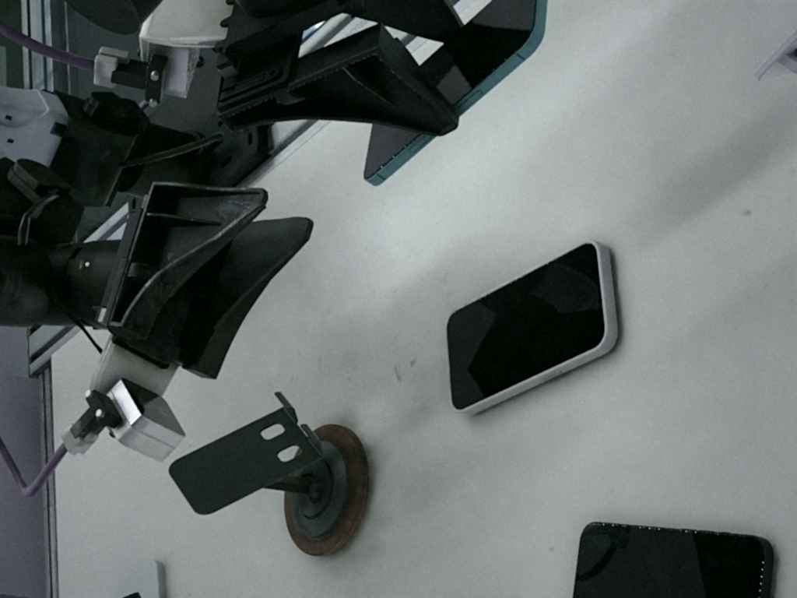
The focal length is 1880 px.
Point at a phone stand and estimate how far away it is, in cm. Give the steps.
Pixel: (335, 502)
Edges: (210, 442), (367, 500)
Size in the image = sqrt((367 - 210)^2 + (500 - 442)^2) = 167 px
Real size: about 11.8 cm
Distance = focal length * real size / size in the image = 1880 * 11.8 / 167 = 132.8 cm
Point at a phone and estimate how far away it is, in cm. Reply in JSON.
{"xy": [552, 328], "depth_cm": 118.1}
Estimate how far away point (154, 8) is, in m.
0.927
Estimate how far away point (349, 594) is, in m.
1.311
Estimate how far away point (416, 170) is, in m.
1.350
